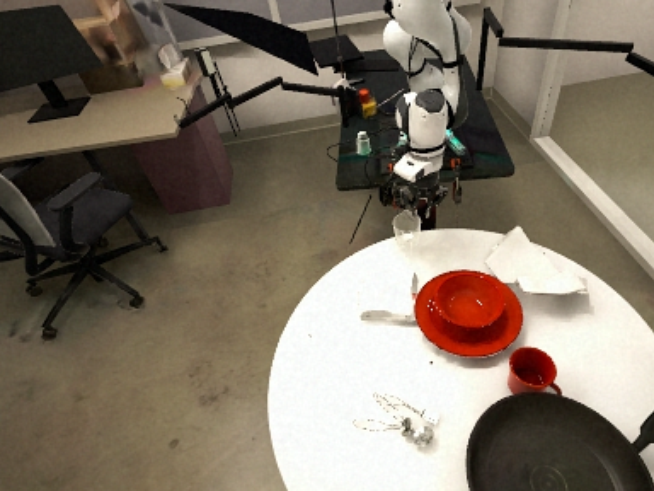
how much farther is the white towel near column 527, row 259 compared to the red mug near column 532, row 369
In mm, please. Around 185 mm deeper.
What distance separates the red bowl near column 479, row 309 from the camera in mm? 995 mm, roughly.
So how far is the red mug near column 532, row 369 from the white towel near column 527, row 259 in mm? They're about 313 mm apart.
What is the true 3D distance from the red bowl near column 479, row 309 to the clear measuring cup near column 406, row 225 in mm? About 351 mm apart.
Estimate how far pixel column 312, row 45 lies from pixel column 220, row 241 in the physical scene. In mm, please. ~1217 mm
Is the distance from the camera to the clear measuring cup near column 406, row 225 smaller than the distance from the camera to pixel column 312, row 45? Return a boolean. true
How far into the scene is pixel column 644, row 430, counting from the camera in mm? 690 mm.
Is pixel column 477, row 333 at a shallower depth than pixel column 220, row 241? Return a boolean. true
